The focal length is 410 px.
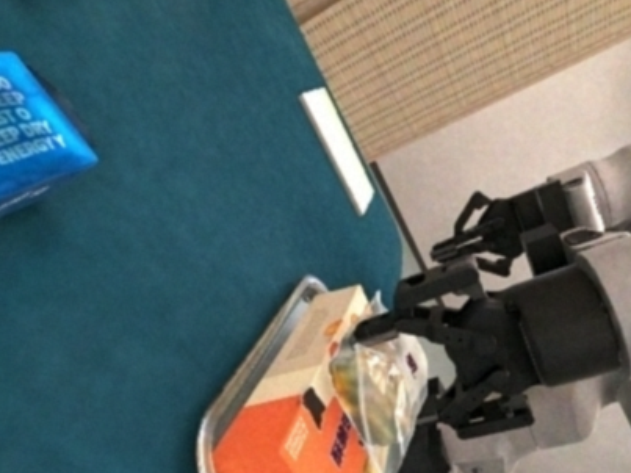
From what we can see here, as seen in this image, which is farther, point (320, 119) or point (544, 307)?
point (320, 119)

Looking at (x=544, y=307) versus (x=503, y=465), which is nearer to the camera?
(x=544, y=307)

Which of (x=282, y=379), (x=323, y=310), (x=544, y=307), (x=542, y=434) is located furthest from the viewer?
(x=542, y=434)

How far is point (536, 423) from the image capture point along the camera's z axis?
0.553m

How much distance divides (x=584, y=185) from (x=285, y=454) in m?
0.403

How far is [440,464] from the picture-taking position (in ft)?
1.899

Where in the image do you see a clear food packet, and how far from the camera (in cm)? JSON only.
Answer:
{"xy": [381, 381], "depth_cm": 24.7}

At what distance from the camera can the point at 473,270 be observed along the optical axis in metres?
0.244

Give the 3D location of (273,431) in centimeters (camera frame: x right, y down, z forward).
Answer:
(-2.5, 11.5, 23.2)

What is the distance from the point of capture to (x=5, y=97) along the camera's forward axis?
19.1 centimetres

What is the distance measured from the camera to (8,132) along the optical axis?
185 millimetres

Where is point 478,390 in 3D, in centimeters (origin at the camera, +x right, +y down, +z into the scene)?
(11.5, 10.9, 26.4)

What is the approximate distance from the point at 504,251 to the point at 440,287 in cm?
31.6

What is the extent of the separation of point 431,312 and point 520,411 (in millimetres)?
102

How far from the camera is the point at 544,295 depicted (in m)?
0.235

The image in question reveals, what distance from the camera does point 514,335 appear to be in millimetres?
251

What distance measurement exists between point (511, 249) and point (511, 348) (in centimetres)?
29.6

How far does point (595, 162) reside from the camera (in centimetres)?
46.0
